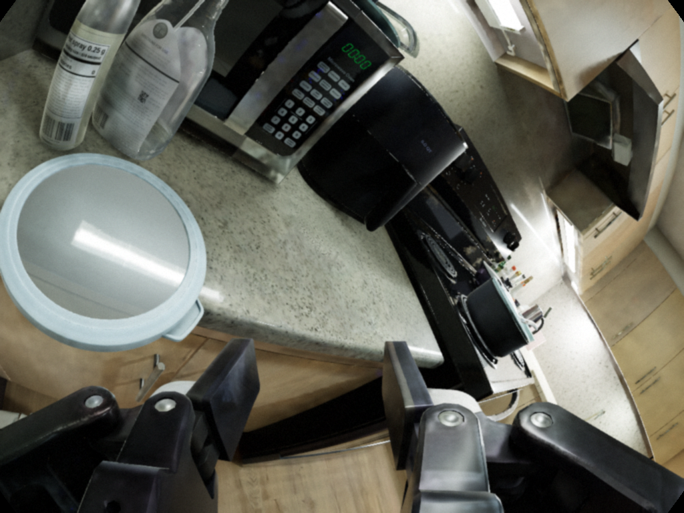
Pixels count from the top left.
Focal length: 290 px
The hand is nearer to either point [195, 214] or the lid at [98, 286], and that one is the lid at [98, 286].
The hand is nearer to either point [306, 134] or the slim bottle at [65, 117], and that one is the slim bottle at [65, 117].
In the photo, point [226, 102] is found to the left of the gripper.
From where the picture was taken, point [226, 102] is about 12 inches away.
In the wrist view, the vertical jog that puts the tool tip in line with point [226, 102] is 8 inches up.
